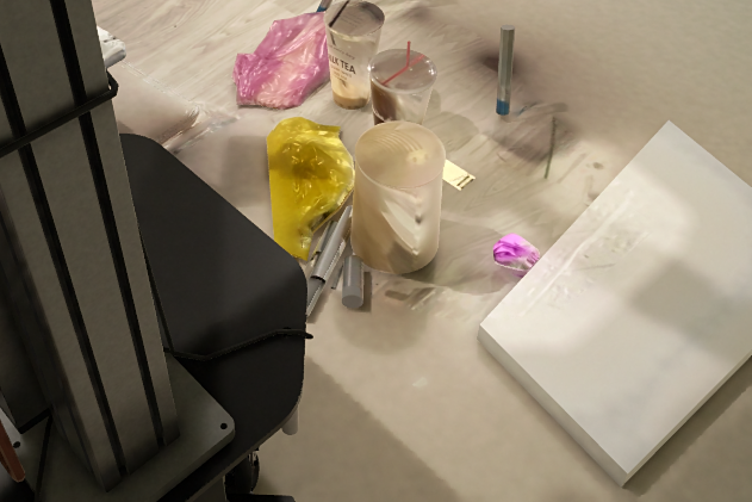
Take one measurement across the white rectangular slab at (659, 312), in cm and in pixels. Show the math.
Real size ≈ 29.9 cm
Opposite edges: (568, 228), (729, 376)
Apparent size = √((729 − 568)² + (376 − 228)²) = 219 px
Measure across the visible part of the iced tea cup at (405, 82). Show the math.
Real size ≈ 10.4 cm
Opposite edges: (370, 82), (434, 82)
Apparent size = 434 − 370 = 64 px
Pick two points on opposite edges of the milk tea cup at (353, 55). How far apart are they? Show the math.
Real size ≈ 19.7 cm
Opposite edges: (353, 0), (353, 109)
Apparent size = 109 − 0 = 109 px
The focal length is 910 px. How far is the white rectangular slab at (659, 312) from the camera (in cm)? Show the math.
Distance from the camera = focal length × real size ÷ apparent size = 910 × 29.9 ÷ 219 = 124.2 cm
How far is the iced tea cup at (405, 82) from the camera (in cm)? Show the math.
Distance from the camera = focal length × real size ÷ apparent size = 910 × 10.4 ÷ 64 = 147.9 cm
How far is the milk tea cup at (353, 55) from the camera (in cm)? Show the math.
Distance from the camera = focal length × real size ÷ apparent size = 910 × 19.7 ÷ 109 = 164.5 cm
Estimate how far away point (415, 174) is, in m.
1.265
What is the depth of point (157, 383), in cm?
74.8
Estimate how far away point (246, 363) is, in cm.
89.4
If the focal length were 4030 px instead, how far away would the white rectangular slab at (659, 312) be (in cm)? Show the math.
Distance from the camera = focal length × real size ÷ apparent size = 4030 × 29.9 ÷ 219 = 550.2 cm
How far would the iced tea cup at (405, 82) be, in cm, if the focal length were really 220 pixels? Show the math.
Distance from the camera = focal length × real size ÷ apparent size = 220 × 10.4 ÷ 64 = 35.8 cm
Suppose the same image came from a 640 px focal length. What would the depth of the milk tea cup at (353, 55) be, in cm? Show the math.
Distance from the camera = focal length × real size ÷ apparent size = 640 × 19.7 ÷ 109 = 115.7 cm
